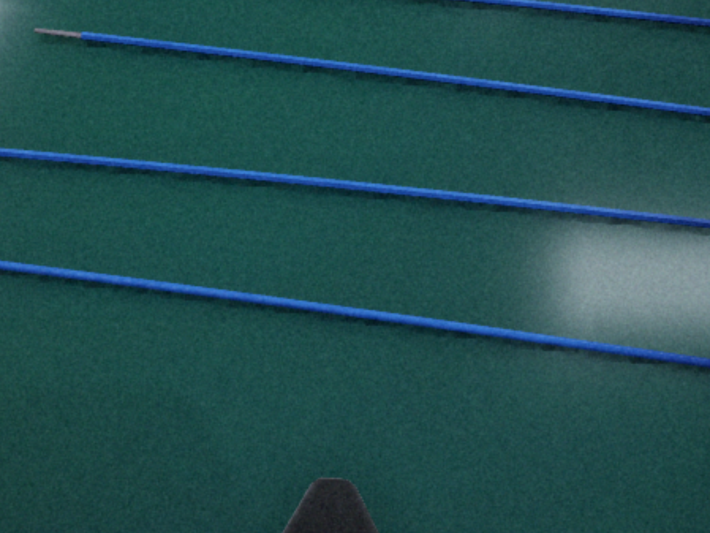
sensor-to-point at (381, 317) distance - 6.2 in
depth at the point at (163, 394) - 5.9 in
3D dist the point at (163, 394) to the point at (381, 317) - 1.4 in
the point at (2, 497) camera range - 5.5 in
